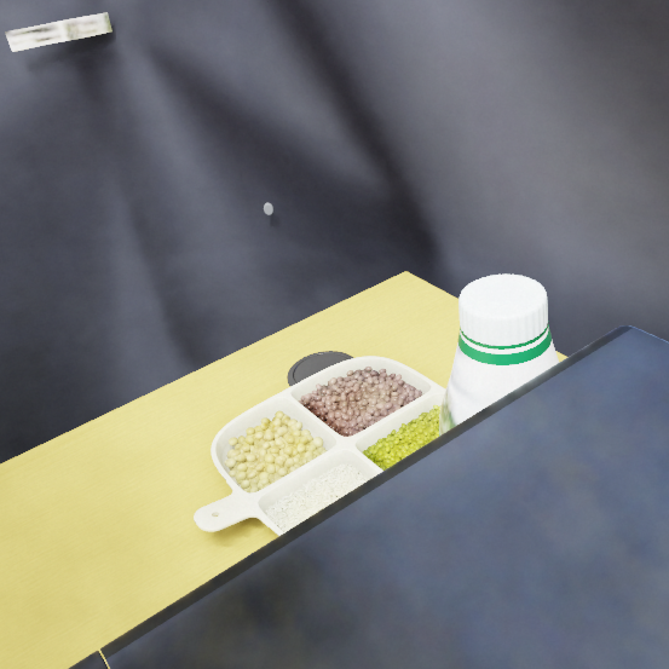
<question>Which has more distance from the camera: the surface at (242, 537) or the surface at (507, 243)?</question>
<answer>the surface at (507, 243)</answer>
<question>How far from the camera would you say the white divided tray seen at (206, 518) is in meters?</question>
<answer>0.493 metres</answer>
<question>I want to know how far the white divided tray seen at (206, 518) is from the surface at (295, 189). In meters, please.</question>
<answer>0.526 metres</answer>
<question>Between the surface at (482, 259) and the surface at (29, 235), what's the distance in meters?</question>
<answer>0.557 metres</answer>
<question>From where the camera stands, is the surface at (29, 235) or the surface at (632, 200) closer?</question>
<answer>the surface at (632, 200)</answer>
<question>Which one is closer up, the surface at (482, 259) or the surface at (295, 189)?</question>
<answer>the surface at (482, 259)</answer>
<question>Distance of the surface at (664, 228) from the lens in meters?</question>
<answer>0.604 metres</answer>
